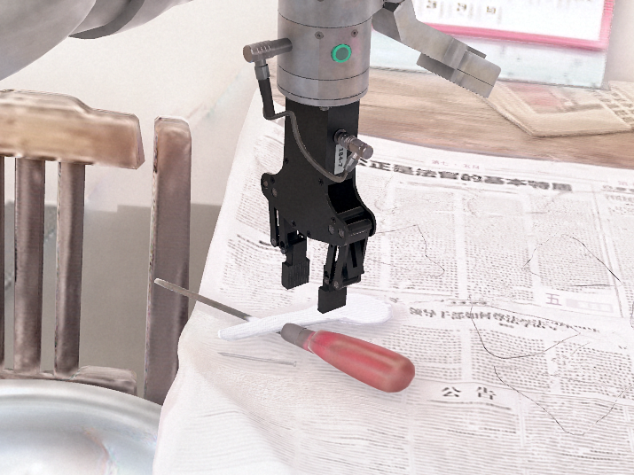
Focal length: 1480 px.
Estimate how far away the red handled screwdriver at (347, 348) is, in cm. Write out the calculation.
True span ~ 2.3 cm
Opposite edges: (339, 370), (352, 336)
Span in the image = sqrt((352 - 339)**2 + (370 - 336)**2) = 36 px
Depth = focal length * true span / span in the image = 1480 * 2.3 / 36 = 94.6 cm
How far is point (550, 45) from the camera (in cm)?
148.4
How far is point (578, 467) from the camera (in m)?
0.912
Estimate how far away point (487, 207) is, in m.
1.219
